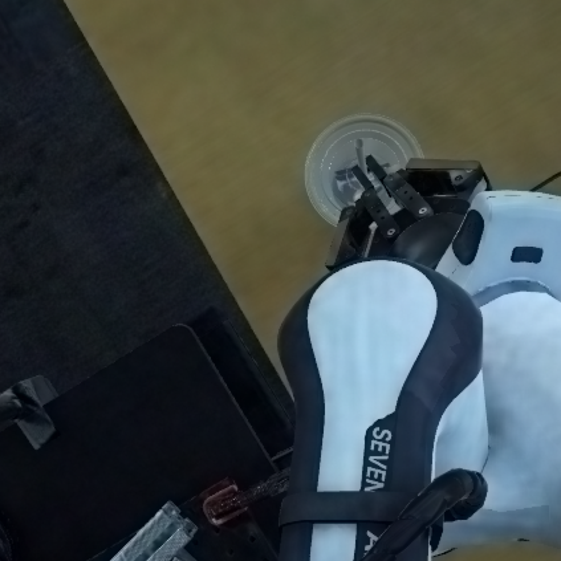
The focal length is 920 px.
**Question:** If you stretched a string from the spot at (300, 88) straight to the spot at (100, 340), how long would it be? Tell me briefly.
**Answer:** ~898 mm

**Question:** Range to the spot at (223, 556)? Tell me briefly.
**Answer:** Looks like 898 mm.

**Question:** What's the distance from my viewpoint to the spot at (194, 452)? Tell me briefly.
**Answer:** Looks like 912 mm.

**Question:** In three-dimensional space, how far apart are the spot at (223, 556) and the spot at (491, 194)? Tell me briefly.
**Answer:** Somewhere around 509 mm.

**Question:** Say the depth of the spot at (100, 340). Tell me briefly.
**Answer:** About 1670 mm.

**Question:** depth from camera for the spot at (227, 459)
Tell me briefly.
**Answer:** I'd say 909 mm.

**Question:** How far does the spot at (491, 194) lie from the point of view of this shot? Tell me briefly.
**Answer:** It's roughly 547 mm from the lens.

**Question:** Distance of the spot at (322, 101) from the lens? Tell me briefly.
**Answer:** It's roughly 897 mm from the lens.

